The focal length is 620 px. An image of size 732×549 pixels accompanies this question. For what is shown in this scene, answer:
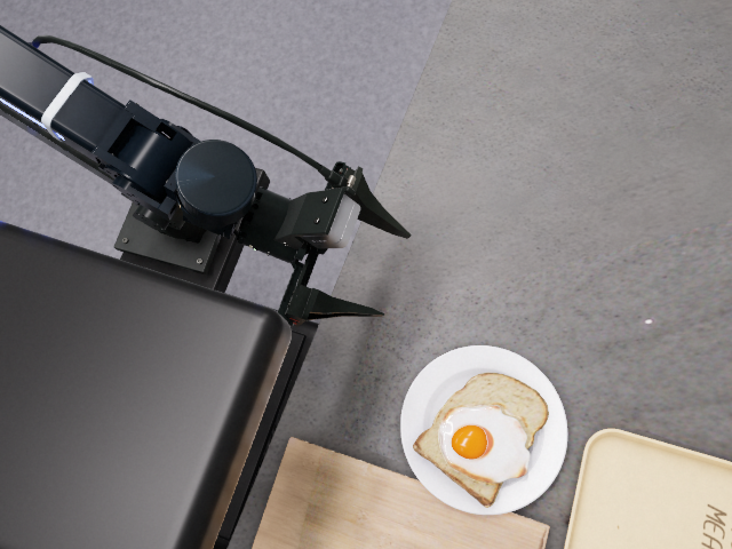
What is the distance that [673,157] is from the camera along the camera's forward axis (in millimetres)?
860

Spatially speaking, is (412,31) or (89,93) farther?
(412,31)

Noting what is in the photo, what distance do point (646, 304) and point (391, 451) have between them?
0.38 meters

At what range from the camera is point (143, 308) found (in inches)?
16.55

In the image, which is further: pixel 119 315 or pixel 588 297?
pixel 588 297

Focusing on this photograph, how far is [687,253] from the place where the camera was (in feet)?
2.69

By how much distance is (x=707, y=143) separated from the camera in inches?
33.89

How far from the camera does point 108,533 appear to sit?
381 millimetres

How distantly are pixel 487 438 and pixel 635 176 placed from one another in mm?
420

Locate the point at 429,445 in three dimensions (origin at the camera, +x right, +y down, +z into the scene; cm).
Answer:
(7.7, 20.7, 74.7)

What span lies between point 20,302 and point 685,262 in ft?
2.52

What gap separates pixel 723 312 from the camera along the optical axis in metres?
0.79

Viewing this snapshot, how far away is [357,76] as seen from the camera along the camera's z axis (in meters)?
1.88

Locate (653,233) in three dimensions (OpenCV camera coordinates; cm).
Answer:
(38.7, -5.5, 83.2)

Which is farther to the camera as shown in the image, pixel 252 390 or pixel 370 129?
pixel 370 129

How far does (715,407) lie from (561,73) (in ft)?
1.66

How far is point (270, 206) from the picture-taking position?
22.14 inches
